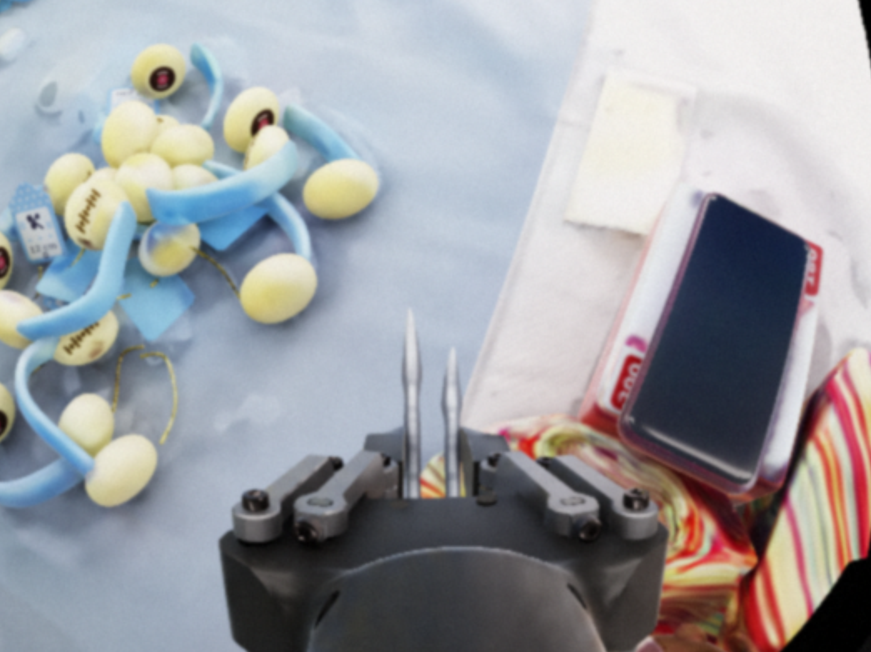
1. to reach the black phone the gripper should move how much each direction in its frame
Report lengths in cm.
13.2 cm right, 2.4 cm up, 5.5 cm forward.
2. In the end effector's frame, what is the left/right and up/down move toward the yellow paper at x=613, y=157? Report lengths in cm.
13.4 cm right, 13.4 cm up.
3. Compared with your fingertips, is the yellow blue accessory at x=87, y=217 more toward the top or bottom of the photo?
Top.
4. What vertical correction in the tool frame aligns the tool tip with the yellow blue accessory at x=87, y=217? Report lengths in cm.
8.8 cm up.
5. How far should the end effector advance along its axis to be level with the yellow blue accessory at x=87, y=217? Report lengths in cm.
10.9 cm.
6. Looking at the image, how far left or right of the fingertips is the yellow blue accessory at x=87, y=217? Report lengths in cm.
20.1 cm left.
